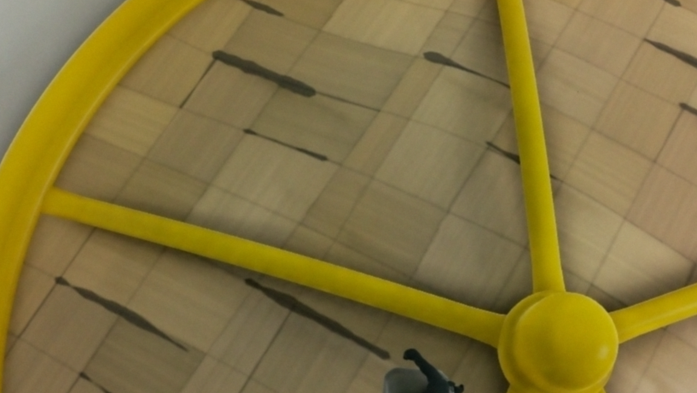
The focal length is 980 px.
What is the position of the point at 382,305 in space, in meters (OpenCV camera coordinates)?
(0.006, 0.018, 0.165)

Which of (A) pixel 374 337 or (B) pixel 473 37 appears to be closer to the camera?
(A) pixel 374 337

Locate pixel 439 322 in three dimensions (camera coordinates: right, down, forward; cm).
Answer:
(1.5, 2.1, 16.3)

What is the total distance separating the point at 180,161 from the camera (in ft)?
0.612

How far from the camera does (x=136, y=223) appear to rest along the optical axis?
178 millimetres

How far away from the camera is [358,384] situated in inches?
6.66

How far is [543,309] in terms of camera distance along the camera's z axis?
0.152 metres

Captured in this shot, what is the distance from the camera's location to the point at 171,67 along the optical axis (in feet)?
0.638

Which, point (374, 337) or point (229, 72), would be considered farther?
point (229, 72)

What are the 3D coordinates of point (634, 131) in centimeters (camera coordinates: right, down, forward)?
(5.5, -1.2, 18.7)

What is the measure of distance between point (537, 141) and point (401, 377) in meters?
0.078

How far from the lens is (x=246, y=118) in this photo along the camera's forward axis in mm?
189

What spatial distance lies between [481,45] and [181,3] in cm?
6.1

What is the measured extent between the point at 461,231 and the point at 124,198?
0.064 metres

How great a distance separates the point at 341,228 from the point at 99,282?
4.6 centimetres

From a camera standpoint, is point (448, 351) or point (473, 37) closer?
point (448, 351)

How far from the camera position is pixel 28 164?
0.188 meters

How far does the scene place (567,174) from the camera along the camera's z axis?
18.1 cm

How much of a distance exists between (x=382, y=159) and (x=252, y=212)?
0.086ft

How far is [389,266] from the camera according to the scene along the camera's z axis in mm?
175

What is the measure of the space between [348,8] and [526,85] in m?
0.041
